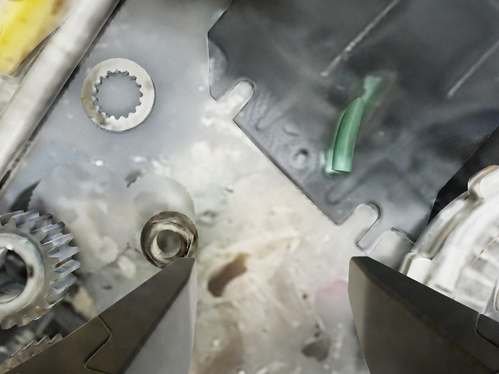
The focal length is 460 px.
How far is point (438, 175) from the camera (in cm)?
16.8
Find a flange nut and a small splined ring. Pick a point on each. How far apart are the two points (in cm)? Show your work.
Flange nut: pixel (147, 244), depth ~ 16.5 cm
Small splined ring: pixel (145, 81), depth ~ 17.2 cm
Difference across the image ~ 6.0 cm
Depth difference = 17.2 - 16.5 = 0.7 cm
Distance = sqrt(difference across the image**2 + depth difference**2) = sqrt(6.0**2 + 0.7**2) = 6.0 cm
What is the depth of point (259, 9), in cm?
16.8
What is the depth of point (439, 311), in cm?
7.4
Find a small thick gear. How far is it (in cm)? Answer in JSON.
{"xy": [9, 305], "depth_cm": 15.1}
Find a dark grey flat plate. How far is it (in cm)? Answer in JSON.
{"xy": [318, 1], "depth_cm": 16.7}
